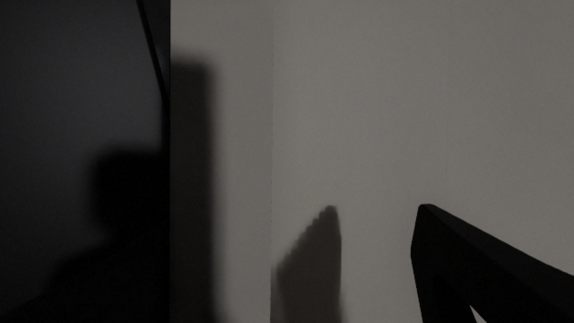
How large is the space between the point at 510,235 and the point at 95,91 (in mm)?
162

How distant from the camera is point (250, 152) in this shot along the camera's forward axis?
0.239 ft

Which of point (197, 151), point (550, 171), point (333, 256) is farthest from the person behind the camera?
point (550, 171)

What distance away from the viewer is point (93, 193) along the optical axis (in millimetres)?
166

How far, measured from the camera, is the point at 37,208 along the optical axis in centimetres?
16.0

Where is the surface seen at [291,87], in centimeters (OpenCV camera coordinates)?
(0.1, -2.4, 14.2)

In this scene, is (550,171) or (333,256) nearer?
(333,256)

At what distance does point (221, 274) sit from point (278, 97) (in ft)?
0.266

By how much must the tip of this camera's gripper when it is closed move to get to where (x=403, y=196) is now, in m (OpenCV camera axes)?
(0.034, -0.002, 0.053)

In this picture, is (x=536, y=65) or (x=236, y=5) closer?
(x=236, y=5)

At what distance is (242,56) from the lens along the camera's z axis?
72mm

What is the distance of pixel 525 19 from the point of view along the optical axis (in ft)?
0.524

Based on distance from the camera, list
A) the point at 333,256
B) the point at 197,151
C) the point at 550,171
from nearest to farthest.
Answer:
the point at 197,151 < the point at 333,256 < the point at 550,171

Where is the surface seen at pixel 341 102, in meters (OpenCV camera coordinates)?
(0.018, -0.019, 0.144)

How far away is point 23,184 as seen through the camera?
158 mm

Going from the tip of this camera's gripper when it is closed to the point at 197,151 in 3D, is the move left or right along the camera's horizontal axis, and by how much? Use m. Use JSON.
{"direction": "left", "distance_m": 0.019}

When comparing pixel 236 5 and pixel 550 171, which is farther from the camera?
pixel 550 171

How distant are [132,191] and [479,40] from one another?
5.46 inches

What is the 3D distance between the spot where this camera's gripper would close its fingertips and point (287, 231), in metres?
0.048

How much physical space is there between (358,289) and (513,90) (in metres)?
0.090

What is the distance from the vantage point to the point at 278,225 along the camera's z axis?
0.143 metres

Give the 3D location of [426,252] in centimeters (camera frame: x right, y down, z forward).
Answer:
(2.8, 1.8, 8.7)

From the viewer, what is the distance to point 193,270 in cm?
6.8

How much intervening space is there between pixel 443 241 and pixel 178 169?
0.047m

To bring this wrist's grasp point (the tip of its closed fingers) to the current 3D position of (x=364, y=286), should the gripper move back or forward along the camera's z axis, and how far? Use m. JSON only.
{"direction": "forward", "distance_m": 0.052}

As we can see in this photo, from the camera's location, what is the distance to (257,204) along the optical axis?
7.4 centimetres

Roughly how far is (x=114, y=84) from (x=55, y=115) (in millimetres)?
24
